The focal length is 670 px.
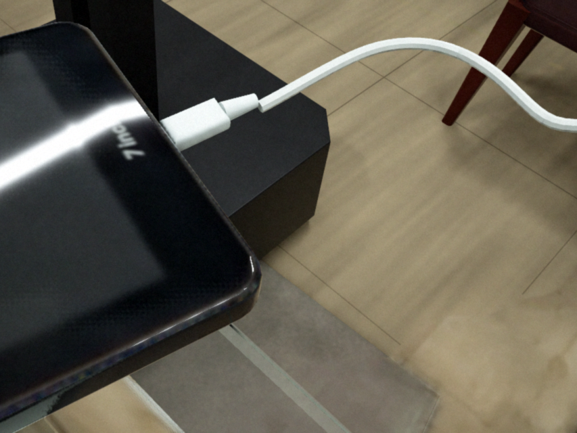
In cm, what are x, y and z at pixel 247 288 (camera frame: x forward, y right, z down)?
(14.9, -0.9, 1.6)

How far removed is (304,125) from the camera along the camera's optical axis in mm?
1221

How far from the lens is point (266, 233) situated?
1222mm

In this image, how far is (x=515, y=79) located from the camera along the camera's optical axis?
1.792m

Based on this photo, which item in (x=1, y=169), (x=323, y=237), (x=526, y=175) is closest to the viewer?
(x=1, y=169)

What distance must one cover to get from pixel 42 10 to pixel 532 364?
1.465 m

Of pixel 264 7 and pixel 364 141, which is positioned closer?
pixel 364 141

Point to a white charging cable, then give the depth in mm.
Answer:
(191,121), 183 mm

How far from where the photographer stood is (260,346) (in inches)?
47.00

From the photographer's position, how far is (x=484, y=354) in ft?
4.079

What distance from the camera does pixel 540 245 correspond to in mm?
1429

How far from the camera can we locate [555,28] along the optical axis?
1273mm

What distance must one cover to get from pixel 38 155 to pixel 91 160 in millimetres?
13

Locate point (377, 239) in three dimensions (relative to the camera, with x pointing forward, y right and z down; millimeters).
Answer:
(1389, 183, 47)

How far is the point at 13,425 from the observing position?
0.129 m

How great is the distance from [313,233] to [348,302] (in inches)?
6.78

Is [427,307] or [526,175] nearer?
[427,307]
